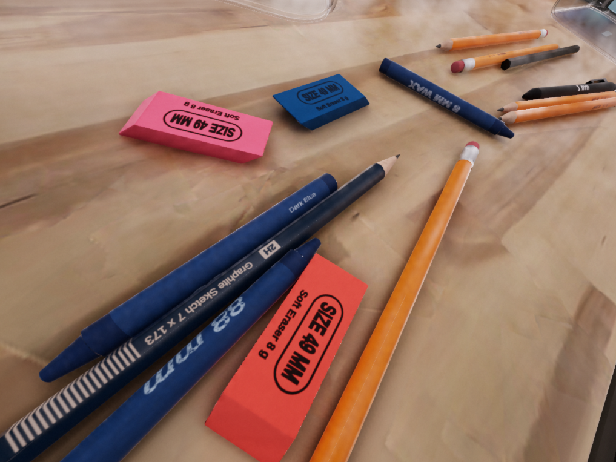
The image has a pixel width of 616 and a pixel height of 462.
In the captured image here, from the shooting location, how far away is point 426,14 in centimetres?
20.8

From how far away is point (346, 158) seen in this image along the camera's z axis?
0.111m

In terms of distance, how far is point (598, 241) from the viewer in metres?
0.113

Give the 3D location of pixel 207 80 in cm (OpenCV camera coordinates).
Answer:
(-4.3, -6.7, 12.0)

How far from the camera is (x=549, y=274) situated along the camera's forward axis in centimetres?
9.9

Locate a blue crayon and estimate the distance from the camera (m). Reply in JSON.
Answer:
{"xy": [109, 338], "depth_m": 0.063}

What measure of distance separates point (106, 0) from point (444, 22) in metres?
0.238

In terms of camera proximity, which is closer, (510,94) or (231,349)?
(231,349)

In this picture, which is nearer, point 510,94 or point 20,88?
point 20,88

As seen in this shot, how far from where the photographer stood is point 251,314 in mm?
69

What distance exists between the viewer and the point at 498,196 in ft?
0.382

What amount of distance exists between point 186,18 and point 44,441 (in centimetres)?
17.1

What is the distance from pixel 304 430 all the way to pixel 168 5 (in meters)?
0.197

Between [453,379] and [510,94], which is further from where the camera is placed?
[510,94]

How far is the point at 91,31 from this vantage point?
0.122 meters

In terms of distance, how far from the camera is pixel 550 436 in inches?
2.76

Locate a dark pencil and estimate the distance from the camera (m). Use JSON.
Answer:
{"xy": [52, 412], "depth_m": 0.056}

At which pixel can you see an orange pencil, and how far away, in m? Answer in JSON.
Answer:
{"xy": [338, 442], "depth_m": 0.058}

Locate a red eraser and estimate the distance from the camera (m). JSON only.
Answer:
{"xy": [315, 305], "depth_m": 0.072}

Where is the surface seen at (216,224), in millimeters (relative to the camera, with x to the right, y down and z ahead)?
(-29, -2, 88)

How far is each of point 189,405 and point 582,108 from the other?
294mm
